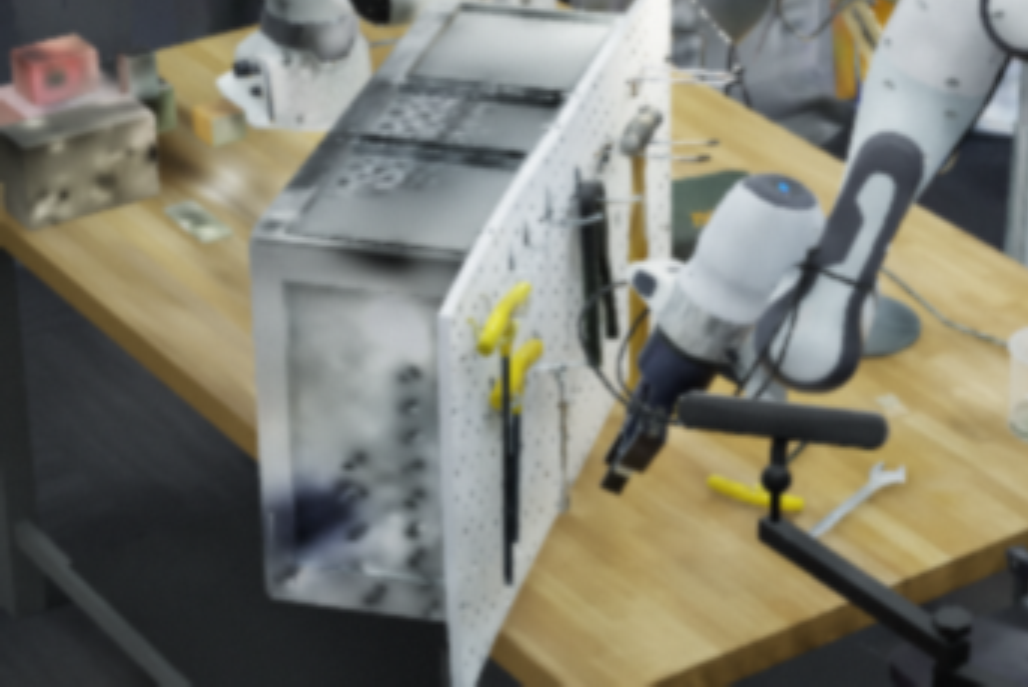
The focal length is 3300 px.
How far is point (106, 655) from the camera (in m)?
4.377
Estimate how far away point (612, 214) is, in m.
3.425
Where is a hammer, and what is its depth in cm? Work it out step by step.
Position in the image: (645, 130)
Opposite edges: (629, 254), (642, 108)
Apparent span = sqrt((642 - 629)**2 + (254 - 108)**2) = 147 px
Physical span ~ 15.3 cm
Depth = focal length * physical span / apparent span = 3300 * 15.3 / 147 = 343.5 cm
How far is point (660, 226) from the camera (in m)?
3.720
